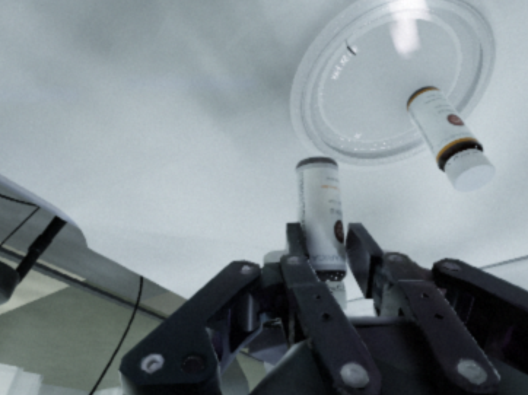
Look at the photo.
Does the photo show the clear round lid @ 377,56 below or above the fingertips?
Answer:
above
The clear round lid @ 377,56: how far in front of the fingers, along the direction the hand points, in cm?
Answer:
roughly 6.5 centimetres
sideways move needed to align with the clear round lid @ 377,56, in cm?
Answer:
4.1 centimetres right
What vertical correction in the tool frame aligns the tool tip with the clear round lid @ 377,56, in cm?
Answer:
9.5 centimetres up
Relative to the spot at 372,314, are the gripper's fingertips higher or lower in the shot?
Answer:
higher
